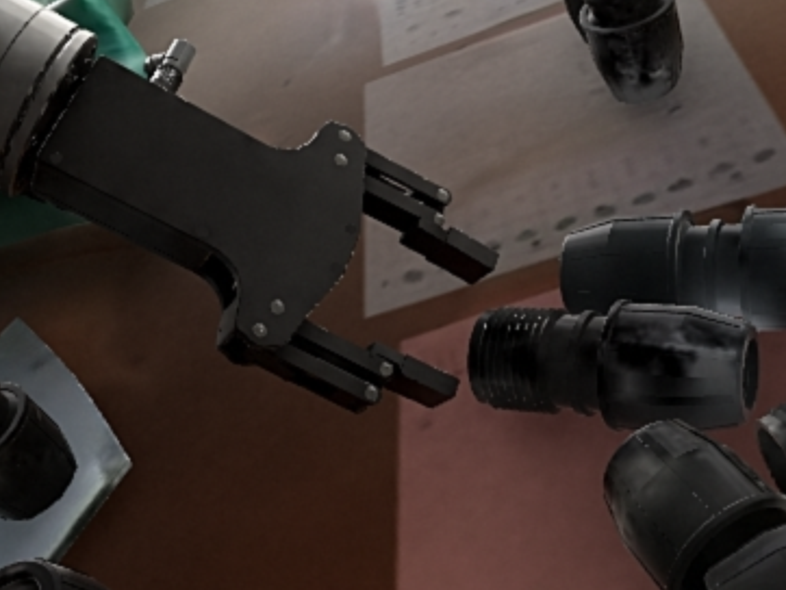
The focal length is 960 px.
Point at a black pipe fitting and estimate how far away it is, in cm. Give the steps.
Pixel: (537, 369)
Edge pixels: (467, 365), (759, 365)
Apparent size = 759 - 467 = 292 px
True size: about 10.2 cm
Distance = focal length * true size / apparent size = 960 * 10.2 / 292 = 33.5 cm
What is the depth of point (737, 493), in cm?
26.5
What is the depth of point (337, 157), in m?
0.328
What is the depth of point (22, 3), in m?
0.277
